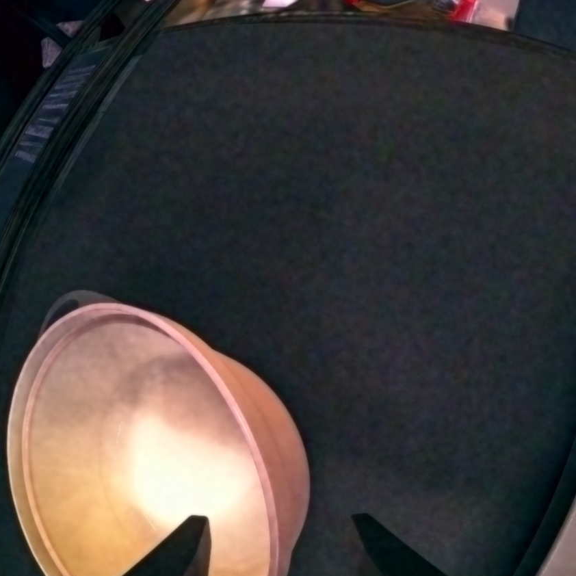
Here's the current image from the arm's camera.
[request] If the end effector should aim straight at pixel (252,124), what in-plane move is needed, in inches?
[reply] left: 0.4, up: 5.2
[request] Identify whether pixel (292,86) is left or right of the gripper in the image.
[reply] right
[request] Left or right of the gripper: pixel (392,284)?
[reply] right
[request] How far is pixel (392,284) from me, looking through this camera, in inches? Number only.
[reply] 4.9
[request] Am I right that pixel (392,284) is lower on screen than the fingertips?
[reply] no
